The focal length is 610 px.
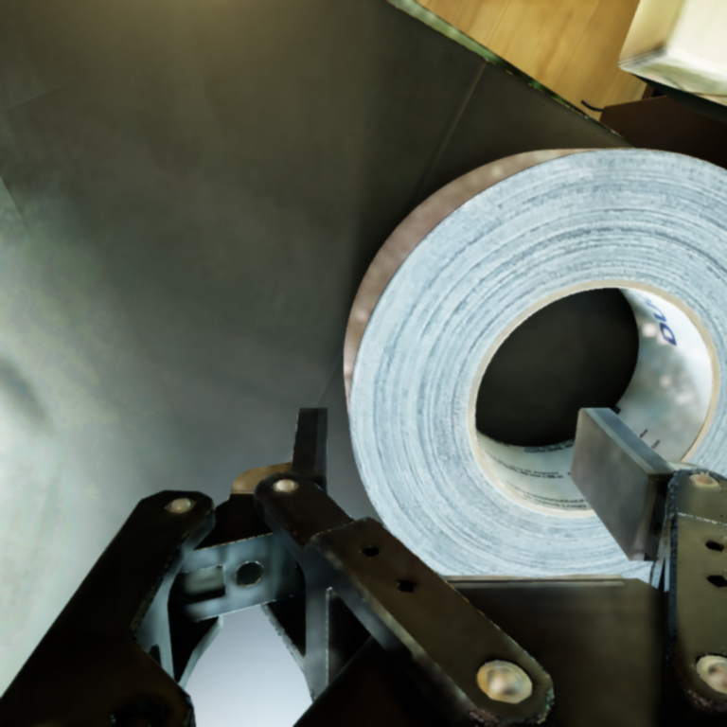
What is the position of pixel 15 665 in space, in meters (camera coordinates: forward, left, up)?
(0.270, 0.153, -0.133)

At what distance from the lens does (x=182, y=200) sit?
0.212 m

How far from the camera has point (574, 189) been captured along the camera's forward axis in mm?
172

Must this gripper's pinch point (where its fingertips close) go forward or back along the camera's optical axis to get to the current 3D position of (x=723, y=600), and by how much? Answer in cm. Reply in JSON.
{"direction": "back", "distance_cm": 8.9}

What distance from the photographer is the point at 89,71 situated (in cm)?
19.7

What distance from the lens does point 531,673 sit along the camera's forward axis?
69mm

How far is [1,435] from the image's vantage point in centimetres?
23.5

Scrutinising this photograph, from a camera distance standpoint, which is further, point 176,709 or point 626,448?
point 626,448

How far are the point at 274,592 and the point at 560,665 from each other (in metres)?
0.056

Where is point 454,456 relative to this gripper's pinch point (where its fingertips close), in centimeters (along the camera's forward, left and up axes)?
(2.8, -0.6, -1.1)

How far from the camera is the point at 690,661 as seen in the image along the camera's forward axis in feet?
0.234

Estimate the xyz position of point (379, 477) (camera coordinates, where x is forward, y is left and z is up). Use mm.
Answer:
(198, -5, -37)

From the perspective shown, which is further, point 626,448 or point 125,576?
point 626,448

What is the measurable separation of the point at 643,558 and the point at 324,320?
135 millimetres

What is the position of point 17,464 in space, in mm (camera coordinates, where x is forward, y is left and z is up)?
(240, 135, -39)

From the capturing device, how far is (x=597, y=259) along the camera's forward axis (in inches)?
7.06

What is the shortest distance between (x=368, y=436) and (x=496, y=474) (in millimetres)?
46

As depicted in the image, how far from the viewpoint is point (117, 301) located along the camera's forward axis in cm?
22.2

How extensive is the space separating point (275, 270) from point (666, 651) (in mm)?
177

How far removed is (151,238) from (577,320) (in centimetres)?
16.0

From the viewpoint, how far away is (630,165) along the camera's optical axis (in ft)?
0.562

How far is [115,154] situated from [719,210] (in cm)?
19.0

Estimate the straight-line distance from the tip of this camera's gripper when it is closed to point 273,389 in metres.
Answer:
0.089

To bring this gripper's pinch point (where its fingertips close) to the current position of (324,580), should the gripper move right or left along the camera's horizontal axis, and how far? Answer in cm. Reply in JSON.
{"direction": "left", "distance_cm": 2.9}

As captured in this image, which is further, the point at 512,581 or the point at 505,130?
the point at 505,130

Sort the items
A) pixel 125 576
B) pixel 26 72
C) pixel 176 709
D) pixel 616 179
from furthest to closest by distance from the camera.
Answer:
pixel 26 72 → pixel 616 179 → pixel 125 576 → pixel 176 709

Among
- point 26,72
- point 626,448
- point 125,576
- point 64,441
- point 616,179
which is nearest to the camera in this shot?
point 125,576
